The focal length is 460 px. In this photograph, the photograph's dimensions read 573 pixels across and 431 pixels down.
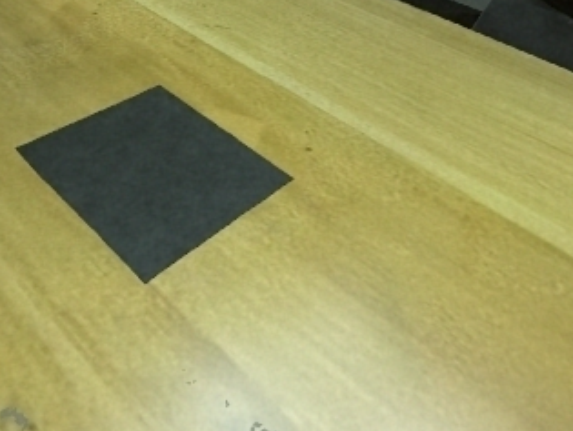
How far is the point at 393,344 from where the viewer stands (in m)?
0.098

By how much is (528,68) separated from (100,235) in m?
0.165

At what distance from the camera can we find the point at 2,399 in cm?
7.2

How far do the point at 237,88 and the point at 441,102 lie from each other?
6.6 cm

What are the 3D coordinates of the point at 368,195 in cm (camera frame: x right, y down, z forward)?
(2.0, -0.5, 12.7)

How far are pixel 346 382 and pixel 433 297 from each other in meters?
0.031

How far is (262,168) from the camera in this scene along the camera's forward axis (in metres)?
0.125

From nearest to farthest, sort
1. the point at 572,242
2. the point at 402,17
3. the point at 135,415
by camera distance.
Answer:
the point at 135,415 < the point at 572,242 < the point at 402,17

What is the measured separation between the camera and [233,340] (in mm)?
90

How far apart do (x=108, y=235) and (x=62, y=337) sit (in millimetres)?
26

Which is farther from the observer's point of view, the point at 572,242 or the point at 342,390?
the point at 572,242

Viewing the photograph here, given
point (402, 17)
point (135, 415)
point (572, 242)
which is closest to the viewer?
point (135, 415)

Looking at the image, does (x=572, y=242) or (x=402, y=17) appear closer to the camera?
(x=572, y=242)

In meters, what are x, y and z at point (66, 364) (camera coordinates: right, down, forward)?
(-0.041, 0.028, 0.079)

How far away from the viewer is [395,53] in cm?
18.0

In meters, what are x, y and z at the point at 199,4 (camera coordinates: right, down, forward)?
(-0.036, -0.085, 0.183)

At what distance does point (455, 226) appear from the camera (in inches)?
4.93

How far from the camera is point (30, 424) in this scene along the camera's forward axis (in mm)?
71

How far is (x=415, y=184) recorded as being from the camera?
133 millimetres

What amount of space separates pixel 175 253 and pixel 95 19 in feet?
0.371

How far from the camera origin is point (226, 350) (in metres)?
0.089

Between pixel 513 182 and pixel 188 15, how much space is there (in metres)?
0.125
